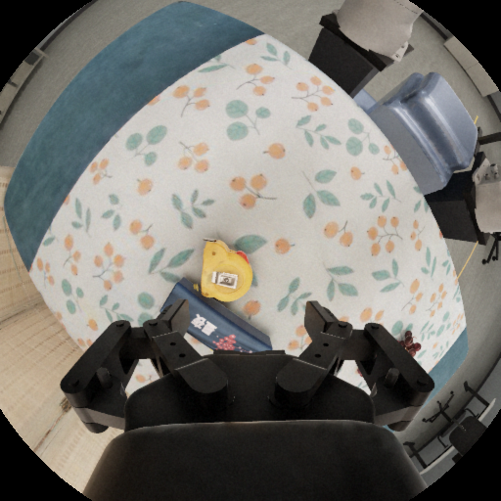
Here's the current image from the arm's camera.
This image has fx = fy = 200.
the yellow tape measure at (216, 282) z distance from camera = 9.8 inches.
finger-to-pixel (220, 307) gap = 5.3 inches.
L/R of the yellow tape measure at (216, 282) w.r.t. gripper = Left.
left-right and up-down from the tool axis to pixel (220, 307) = Left 1.4 inches and down 2.0 inches.
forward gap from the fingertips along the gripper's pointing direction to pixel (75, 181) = 5.4 inches.
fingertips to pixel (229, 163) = Left 0.9 inches, up 5.8 inches and forward 5.5 inches.
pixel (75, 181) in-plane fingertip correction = Left 12.0 inches and up 5.9 inches.
